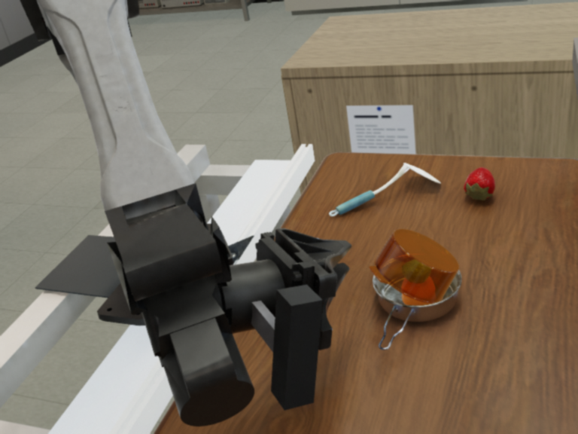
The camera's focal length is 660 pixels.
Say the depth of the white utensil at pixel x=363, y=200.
914 millimetres
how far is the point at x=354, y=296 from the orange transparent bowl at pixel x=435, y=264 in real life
118 millimetres
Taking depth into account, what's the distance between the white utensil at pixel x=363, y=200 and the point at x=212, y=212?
380 millimetres
